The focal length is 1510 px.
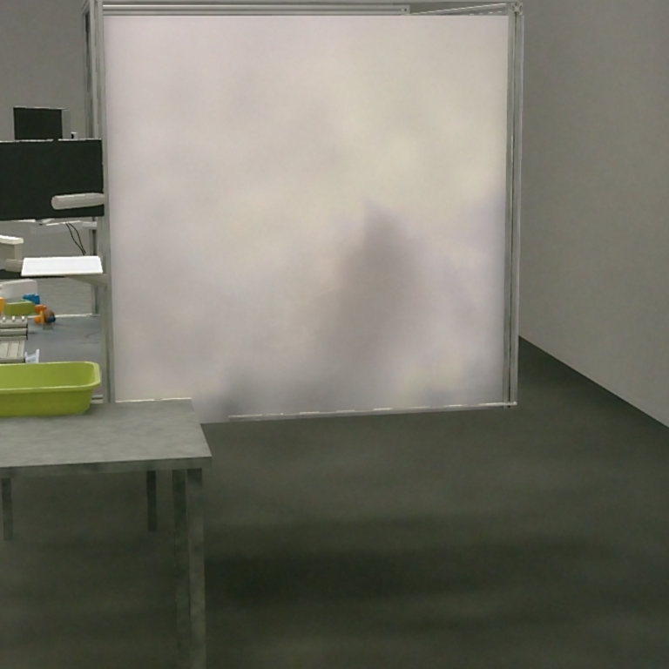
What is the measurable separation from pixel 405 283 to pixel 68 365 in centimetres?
87.0

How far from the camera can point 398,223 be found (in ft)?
12.448

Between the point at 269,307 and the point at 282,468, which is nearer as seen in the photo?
the point at 269,307

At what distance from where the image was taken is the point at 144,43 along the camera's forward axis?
359.8cm

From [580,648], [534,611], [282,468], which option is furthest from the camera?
[282,468]

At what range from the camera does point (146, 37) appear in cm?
359.7

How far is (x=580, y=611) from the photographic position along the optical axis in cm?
439.6

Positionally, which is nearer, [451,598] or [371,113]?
[371,113]

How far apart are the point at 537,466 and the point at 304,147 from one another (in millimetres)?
2579

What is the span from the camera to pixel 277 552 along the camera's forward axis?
4.929m

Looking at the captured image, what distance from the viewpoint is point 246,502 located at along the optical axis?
17.991 feet

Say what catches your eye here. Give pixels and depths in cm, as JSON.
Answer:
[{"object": "yellow-green basin", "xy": [64, 389], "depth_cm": 354.1}]

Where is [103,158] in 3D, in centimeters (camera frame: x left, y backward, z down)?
(55.1, -360.6, -41.8)

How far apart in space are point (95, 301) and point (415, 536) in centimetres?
132.4

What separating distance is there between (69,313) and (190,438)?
196.2 cm

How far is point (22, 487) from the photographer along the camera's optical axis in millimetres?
5684

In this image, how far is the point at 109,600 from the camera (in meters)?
4.505

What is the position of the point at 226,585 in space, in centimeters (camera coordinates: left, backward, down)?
(32.9, -462.5, 76.8)
